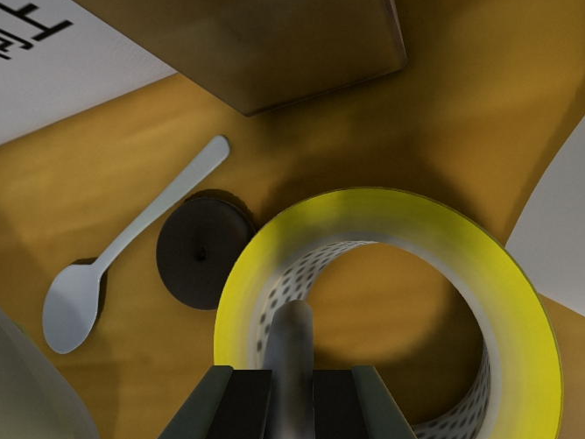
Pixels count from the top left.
How far does the camera sit from the white spoon at column 69, row 331? (in mm)
Answer: 242
Say the depth of the yellow tape roll at column 525, row 434. (in mm)
Answer: 107
Estimate the camera's range to point column 97, row 60. (in mm)
Answer: 201
Give me the range from the camera to point column 198, row 280. (in mm)
Answer: 196
Which has the lower depth value, point column 201, row 202 or point column 223, row 89?
Answer: point column 223, row 89
